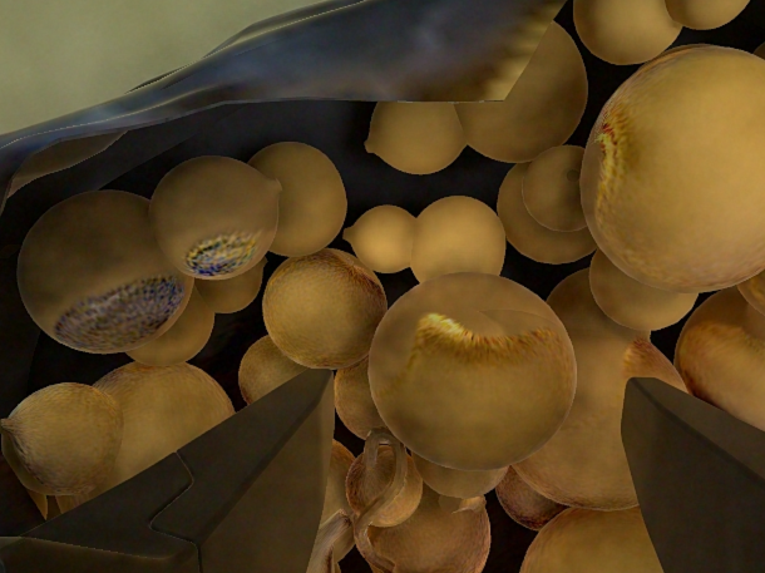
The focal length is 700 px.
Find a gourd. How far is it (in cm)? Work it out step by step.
Position in the image: (433, 384)
Opposite edges: (416, 286), (528, 457)
Size in pixels = √((528 − 416)² + (457 − 286)²) = 204 px
Real size ≈ 3.4 cm
Depth = focal length × real size ÷ size in pixels = 700 × 3.4 ÷ 204 = 11.7 cm
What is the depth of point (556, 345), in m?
0.114
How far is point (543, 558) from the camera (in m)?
0.141
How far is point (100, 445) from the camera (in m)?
0.123
